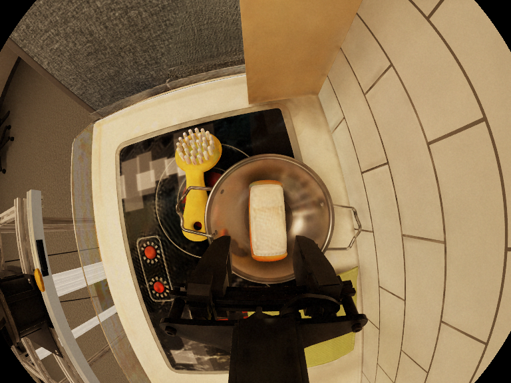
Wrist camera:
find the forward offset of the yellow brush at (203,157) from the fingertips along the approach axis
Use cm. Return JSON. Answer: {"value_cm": 5.3}
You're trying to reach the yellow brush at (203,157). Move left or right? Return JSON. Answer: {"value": "left"}
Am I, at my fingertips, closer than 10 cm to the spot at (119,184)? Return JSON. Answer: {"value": false}
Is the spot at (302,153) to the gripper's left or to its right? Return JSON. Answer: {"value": "right"}
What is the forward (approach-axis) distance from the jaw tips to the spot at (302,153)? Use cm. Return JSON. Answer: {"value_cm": 7.6}
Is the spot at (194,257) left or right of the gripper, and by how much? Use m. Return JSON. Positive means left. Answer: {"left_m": 0.061}
